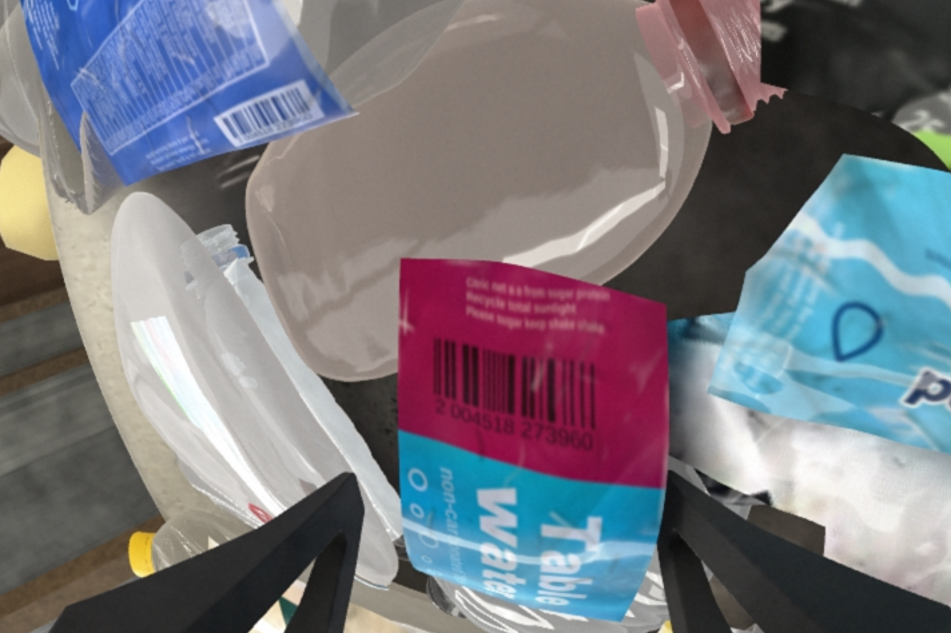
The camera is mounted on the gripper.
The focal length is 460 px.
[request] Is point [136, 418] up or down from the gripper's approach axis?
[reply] In gripper coordinates, the vertical direction toward point [136, 418] is down.
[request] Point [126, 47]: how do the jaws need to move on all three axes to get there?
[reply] Shift 10.3 centimetres left, 11.4 centimetres up and 1.8 centimetres forward.
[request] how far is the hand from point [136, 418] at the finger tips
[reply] 24.4 centimetres, roughly.
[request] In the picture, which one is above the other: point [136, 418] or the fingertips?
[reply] In the picture, point [136, 418] is above the fingertips.
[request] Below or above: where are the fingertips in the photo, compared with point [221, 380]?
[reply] The fingertips appear below point [221, 380] in the photo.
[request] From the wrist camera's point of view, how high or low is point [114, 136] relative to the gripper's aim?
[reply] Move 9.2 centimetres up.
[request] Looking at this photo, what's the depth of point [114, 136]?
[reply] 11.9 centimetres.
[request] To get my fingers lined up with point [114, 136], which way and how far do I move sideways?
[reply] 14.2 centimetres left.
